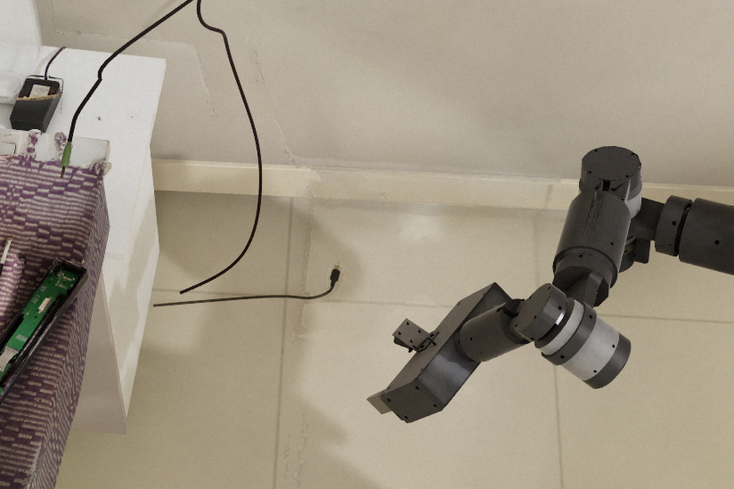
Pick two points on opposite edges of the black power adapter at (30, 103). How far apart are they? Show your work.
Actual size ≈ 5.3 cm
Endpoints: (17, 98), (54, 113)
Size in pixels = sqrt((54 - 17)^2 + (113 - 98)^2) = 40 px
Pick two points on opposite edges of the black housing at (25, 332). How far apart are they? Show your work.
Actual size ≈ 4.0 cm
Endpoints: (10, 321), (42, 344)
Size in pixels = sqrt((42 - 10)^2 + (344 - 321)^2) = 39 px
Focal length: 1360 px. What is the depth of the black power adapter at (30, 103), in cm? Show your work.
Distance = focal length * actual size / size in pixels = 1360 * 5.3 / 40 = 180.2 cm
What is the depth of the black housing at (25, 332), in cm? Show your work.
Distance = focal length * actual size / size in pixels = 1360 * 4.0 / 39 = 139.5 cm
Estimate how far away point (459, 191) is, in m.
2.369
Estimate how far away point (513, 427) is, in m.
2.173
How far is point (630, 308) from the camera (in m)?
2.308
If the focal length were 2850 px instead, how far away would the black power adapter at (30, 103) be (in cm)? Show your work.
Distance = focal length * actual size / size in pixels = 2850 * 5.3 / 40 = 377.6 cm
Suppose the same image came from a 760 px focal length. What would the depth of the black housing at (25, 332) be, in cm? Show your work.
Distance = focal length * actual size / size in pixels = 760 * 4.0 / 39 = 77.9 cm
